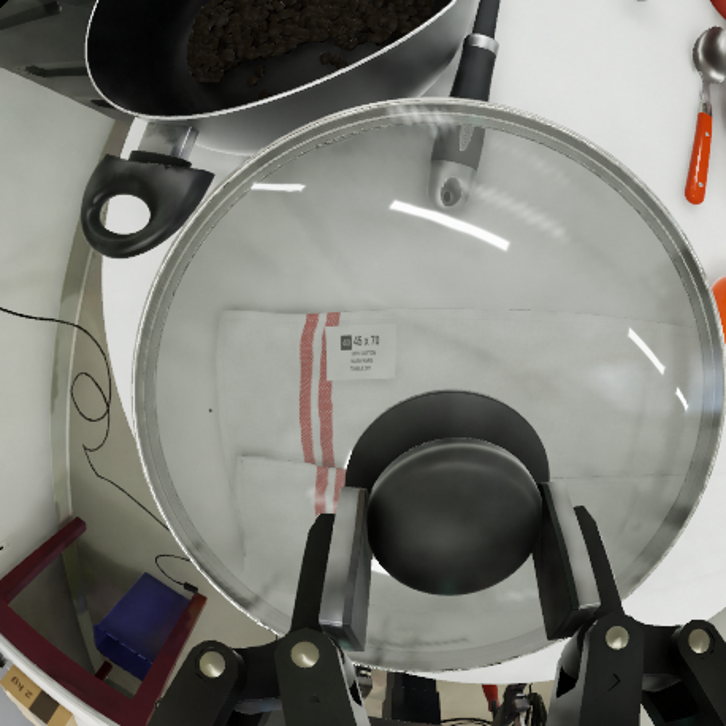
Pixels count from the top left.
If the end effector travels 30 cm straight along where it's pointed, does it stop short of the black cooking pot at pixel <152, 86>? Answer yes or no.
no
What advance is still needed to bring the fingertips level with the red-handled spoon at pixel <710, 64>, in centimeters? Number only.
25.8
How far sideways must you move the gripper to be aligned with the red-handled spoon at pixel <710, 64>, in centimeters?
right 25.0
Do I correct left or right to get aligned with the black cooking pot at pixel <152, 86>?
left
